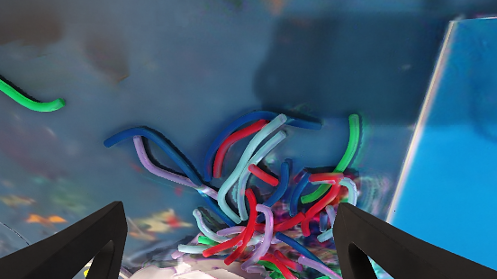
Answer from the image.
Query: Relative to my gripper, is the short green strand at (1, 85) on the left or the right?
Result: left
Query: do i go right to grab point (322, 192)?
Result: yes
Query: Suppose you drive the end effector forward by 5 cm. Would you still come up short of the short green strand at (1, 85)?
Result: yes
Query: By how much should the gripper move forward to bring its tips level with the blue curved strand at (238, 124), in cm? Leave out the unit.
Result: 12.4
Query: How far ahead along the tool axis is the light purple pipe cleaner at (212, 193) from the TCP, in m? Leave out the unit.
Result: 0.122
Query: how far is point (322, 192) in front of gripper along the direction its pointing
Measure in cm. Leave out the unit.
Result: 12.0
